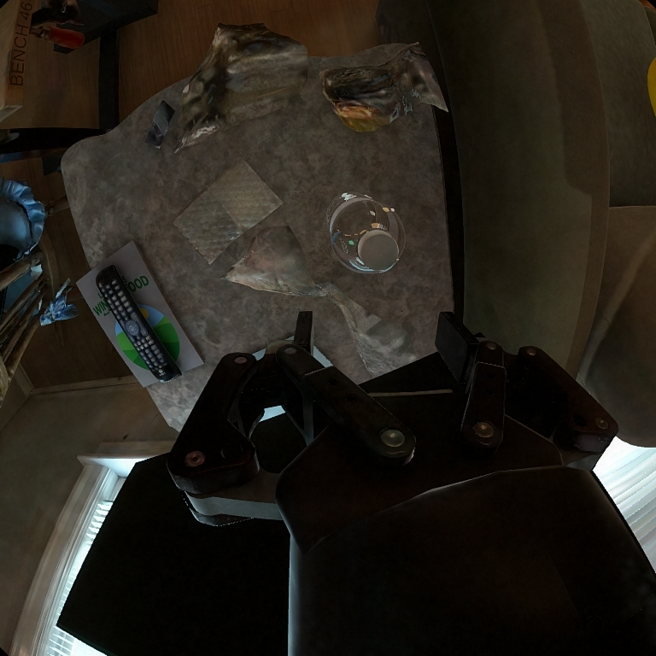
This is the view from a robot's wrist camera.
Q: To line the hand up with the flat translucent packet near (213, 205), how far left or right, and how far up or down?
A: left: 16.7 centimetres and up: 5.0 centimetres
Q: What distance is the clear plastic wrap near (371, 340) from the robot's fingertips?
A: about 28.6 centimetres
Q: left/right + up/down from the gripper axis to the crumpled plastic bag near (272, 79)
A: left: 8.5 centimetres and up: 20.9 centimetres
